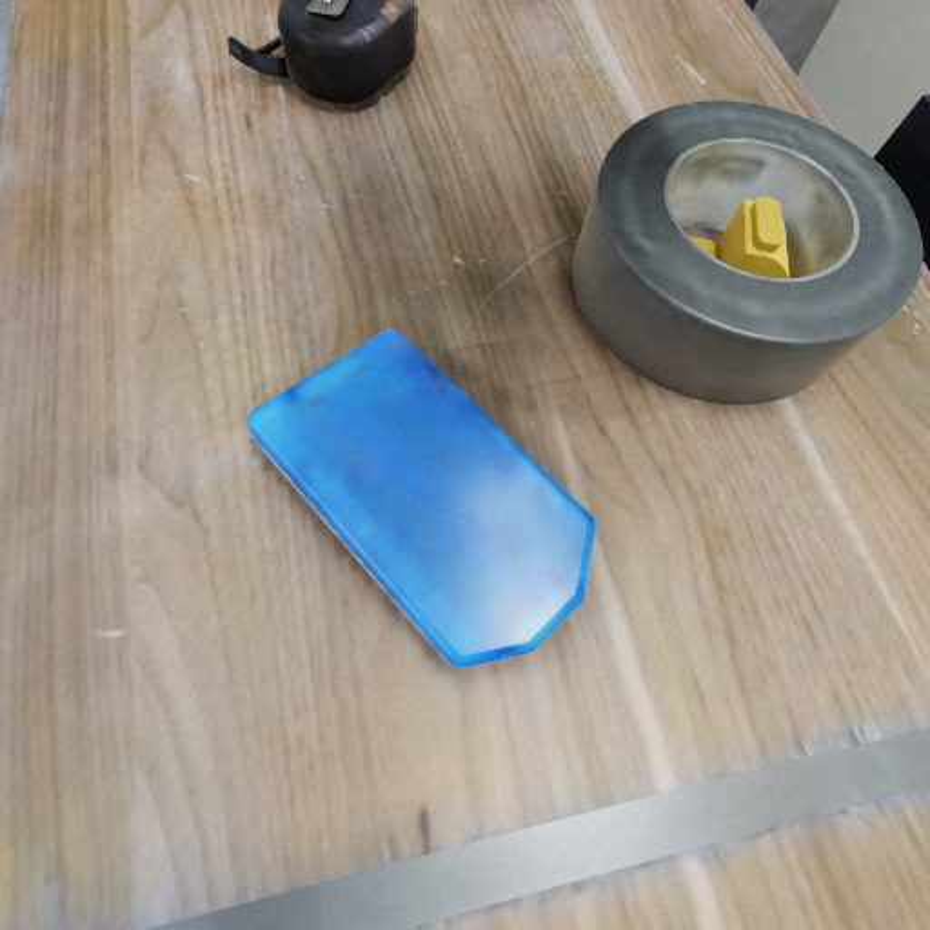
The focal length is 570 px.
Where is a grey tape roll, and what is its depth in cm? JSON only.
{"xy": [832, 218], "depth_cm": 24.6}
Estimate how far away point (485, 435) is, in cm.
21.6
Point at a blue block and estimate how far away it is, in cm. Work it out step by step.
Position in the image: (395, 464)
Edges: (325, 365), (554, 630)
Size in pixels = sqrt((554 - 325)^2 + (630 - 365)^2) = 350 px
True size ≈ 13.2 cm
Distance = focal length * true size / size in pixels = 570 * 13.2 / 350 = 21.5 cm
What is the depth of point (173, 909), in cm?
17.1
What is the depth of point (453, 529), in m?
0.200
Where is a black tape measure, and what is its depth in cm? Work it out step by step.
Position in the image: (326, 68)
Edges: (228, 52), (415, 52)
Size in pixels = 415 - 228 = 187 px
True size ≈ 10.2 cm
Distance = focal length * true size / size in pixels = 570 * 10.2 / 187 = 31.1 cm
